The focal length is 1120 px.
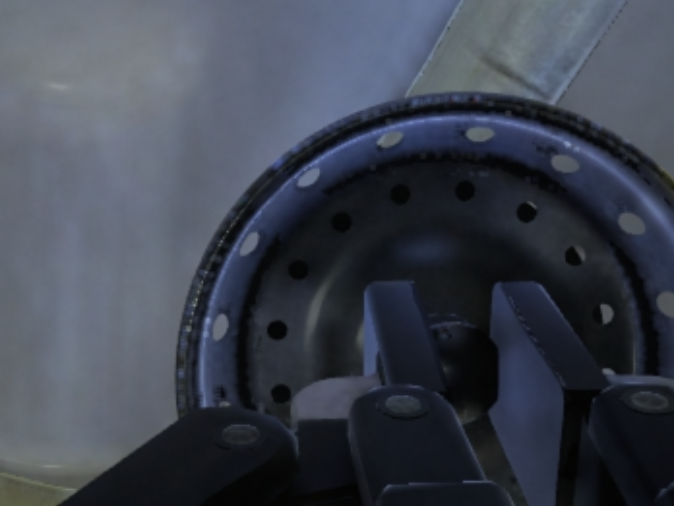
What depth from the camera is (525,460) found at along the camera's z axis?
0.152 meters

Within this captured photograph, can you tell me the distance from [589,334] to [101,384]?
22.1 centimetres

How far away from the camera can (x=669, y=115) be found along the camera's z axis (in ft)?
0.856

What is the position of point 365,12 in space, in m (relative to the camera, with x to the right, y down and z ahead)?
(0.007, -0.063, 0.291)

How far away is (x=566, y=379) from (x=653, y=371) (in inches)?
1.94

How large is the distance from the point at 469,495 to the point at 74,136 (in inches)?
14.17

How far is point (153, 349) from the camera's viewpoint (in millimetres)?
367

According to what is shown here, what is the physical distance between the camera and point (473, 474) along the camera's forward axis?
0.366 feet

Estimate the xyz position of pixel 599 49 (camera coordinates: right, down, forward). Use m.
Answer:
(0.057, -0.045, 0.248)

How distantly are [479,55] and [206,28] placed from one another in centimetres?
18.4

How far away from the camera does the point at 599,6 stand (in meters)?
0.242

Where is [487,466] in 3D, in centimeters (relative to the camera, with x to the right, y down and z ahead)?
(2.4, 3.4, 18.3)

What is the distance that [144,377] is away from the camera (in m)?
0.363

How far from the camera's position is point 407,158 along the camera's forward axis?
0.580 feet

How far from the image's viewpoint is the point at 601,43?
24.7cm

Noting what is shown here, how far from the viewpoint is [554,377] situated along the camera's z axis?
138 mm

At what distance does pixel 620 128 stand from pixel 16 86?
25.9cm
